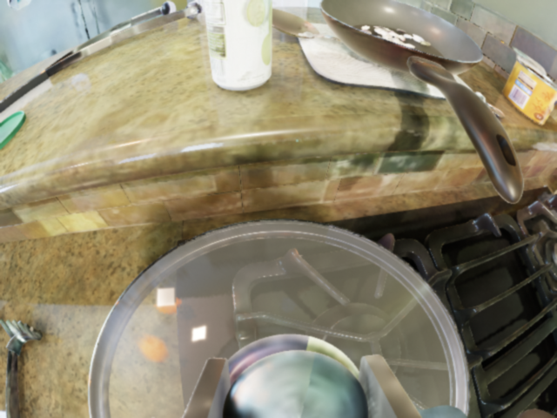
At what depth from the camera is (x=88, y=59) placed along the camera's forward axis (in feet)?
0.99

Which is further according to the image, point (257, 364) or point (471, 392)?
point (471, 392)

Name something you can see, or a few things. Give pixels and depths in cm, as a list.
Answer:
- grate (540, 209): 29.5 cm
- food container (533, 82): 19.9 cm
- black pan (506, 174): 9.1 cm

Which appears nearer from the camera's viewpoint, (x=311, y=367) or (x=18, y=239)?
(x=311, y=367)

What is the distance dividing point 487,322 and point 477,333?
0.082 ft

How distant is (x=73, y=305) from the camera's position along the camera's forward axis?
0.24 metres

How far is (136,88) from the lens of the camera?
0.22m

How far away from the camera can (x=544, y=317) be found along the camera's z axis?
231 mm

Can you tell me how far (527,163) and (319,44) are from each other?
48.9 centimetres

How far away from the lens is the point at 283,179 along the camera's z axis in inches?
11.80

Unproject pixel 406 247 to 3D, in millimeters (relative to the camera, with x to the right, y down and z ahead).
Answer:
(146, 44, 276)

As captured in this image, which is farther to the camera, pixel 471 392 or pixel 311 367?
pixel 471 392

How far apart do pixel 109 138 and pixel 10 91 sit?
46.9 cm

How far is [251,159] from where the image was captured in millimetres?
189

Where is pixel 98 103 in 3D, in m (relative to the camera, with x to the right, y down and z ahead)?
(-0.178, -0.105, 0.204)

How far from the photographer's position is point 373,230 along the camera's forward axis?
1.052ft

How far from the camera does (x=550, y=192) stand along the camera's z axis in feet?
1.28

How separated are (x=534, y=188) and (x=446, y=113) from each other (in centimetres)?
47.8
